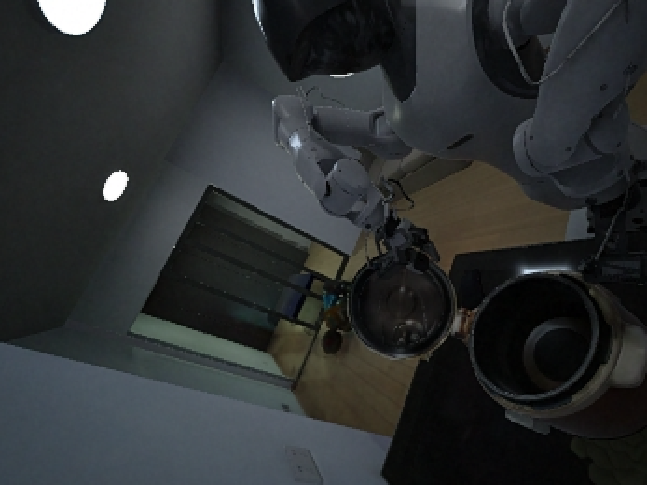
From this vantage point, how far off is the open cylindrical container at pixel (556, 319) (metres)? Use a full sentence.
The distance between the lens and the open cylindrical container at pixel (556, 319) is 0.533 m.
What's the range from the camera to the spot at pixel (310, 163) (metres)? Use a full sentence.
The z-distance from the camera to the spot at pixel (310, 163) is 0.600 m.
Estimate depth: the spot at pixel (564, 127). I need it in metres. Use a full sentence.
The scene depth at the spot at pixel (564, 127) is 0.284 m.
